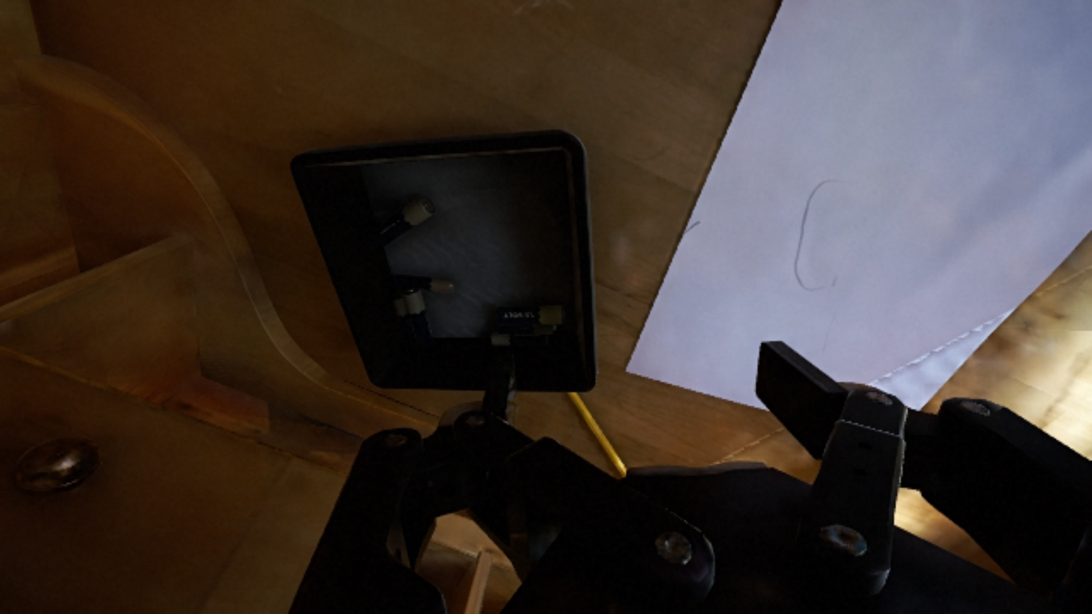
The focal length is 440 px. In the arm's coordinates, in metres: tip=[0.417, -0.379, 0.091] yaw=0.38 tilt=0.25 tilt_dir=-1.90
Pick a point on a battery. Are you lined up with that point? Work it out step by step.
Battery: pixel (388, 234)
Where the gripper would land: (624, 227)
Offset right in the image ≈ -0.160 m
Offset up in the image ≈ 0.001 m
Image right, in the arm's axes = (cos(yaw), sin(yaw)) = (cos(0.38), sin(0.38)) = (0.929, 0.371)
Image up, in the arm's axes = (-sin(yaw), cos(yaw)) = (-0.371, 0.929)
Move = offset right * image right + offset up * image up = -0.160 * (0.929, 0.371) + 0.001 * (-0.371, 0.929) = (-0.149, -0.058) m
Target = tip + move = (0.417, -0.379) + (-0.149, -0.058) = (0.268, -0.437) m
Distance to move = sqrt((-0.149)^2 + (-0.058)^2) = 0.160 m
Lined up (within 0.02 m)? 0.160 >= 0.02, so no
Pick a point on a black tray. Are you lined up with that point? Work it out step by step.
Black tray: pixel (488, 214)
Where the gripper would land: (624, 227)
Offset right in the image ≈ -0.092 m
Offset up in the image ≈ 0.011 m
Image right, in the arm's axes = (cos(yaw), sin(yaw)) = (cos(0.38), sin(0.38)) = (0.929, 0.371)
Image up, in the arm's axes = (-sin(yaw), cos(yaw)) = (-0.371, 0.929)
Move = offset right * image right + offset up * image up = -0.092 * (0.929, 0.371) + 0.011 * (-0.371, 0.929) = (-0.090, -0.024) m
Target = tip + move = (0.417, -0.379) + (-0.090, -0.024) = (0.327, -0.403) m
Distance to move = sqrt((-0.090)^2 + (-0.024)^2) = 0.093 m
Lined up (within 0.02 m)? 0.093 >= 0.02, so no
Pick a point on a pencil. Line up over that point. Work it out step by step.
Pencil: pixel (615, 459)
Where the gripper would land: (624, 227)
Offset right in the image ≈ 0.000 m
Offset up in the image ≈ -0.214 m
Image right, in the arm's axes = (cos(yaw), sin(yaw)) = (cos(0.38), sin(0.38)) = (0.929, 0.371)
Image up, in the arm's axes = (-sin(yaw), cos(yaw)) = (-0.371, 0.929)
Move = offset right * image right + offset up * image up = 0.000 * (0.929, 0.371) + (-0.214) * (-0.371, 0.929) = (0.079, -0.199) m
Target = tip + move = (0.417, -0.379) + (0.079, -0.199) = (0.496, -0.578) m
Distance to move = sqrt(0.079^2 + (-0.199)^2) = 0.214 m
Lined up already (within 0.02 m)? 0.214 >= 0.02, so no
